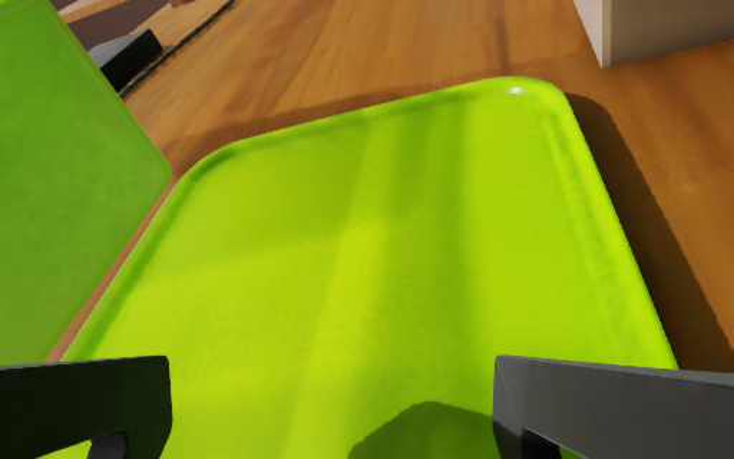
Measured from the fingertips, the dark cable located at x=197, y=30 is 0.436 m away.
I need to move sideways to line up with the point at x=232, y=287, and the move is 0.035 m to the left.
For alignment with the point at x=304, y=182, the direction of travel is left.
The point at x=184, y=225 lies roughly 0.117 m from the fingertips.
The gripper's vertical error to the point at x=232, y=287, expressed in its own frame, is 0.003 m up.
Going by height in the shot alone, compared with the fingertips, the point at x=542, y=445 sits lower.
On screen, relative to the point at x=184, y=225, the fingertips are lower.
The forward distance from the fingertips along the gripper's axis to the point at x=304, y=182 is 0.091 m.
